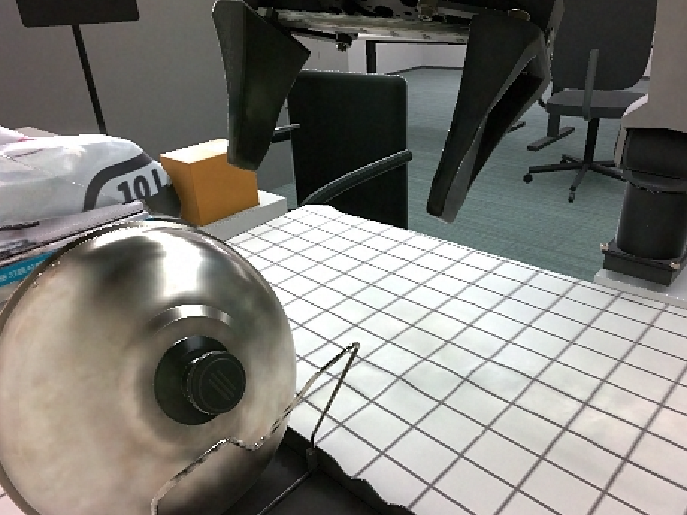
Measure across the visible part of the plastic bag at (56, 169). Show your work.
Actual size ≈ 10.9 cm
Opposite edges: (55, 137), (59, 217)
Size in pixels = sqrt((59 - 55)^2 + (217 - 137)^2) = 80 px
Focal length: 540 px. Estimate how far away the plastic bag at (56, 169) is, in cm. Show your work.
Depth = focal length * actual size / size in pixels = 540 * 10.9 / 80 = 73.6 cm
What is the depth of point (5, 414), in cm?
28.7
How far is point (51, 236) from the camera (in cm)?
70.4
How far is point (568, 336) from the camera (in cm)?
55.2
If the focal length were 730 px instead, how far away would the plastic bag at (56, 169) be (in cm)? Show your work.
Depth = focal length * actual size / size in pixels = 730 * 10.9 / 80 = 99.5 cm
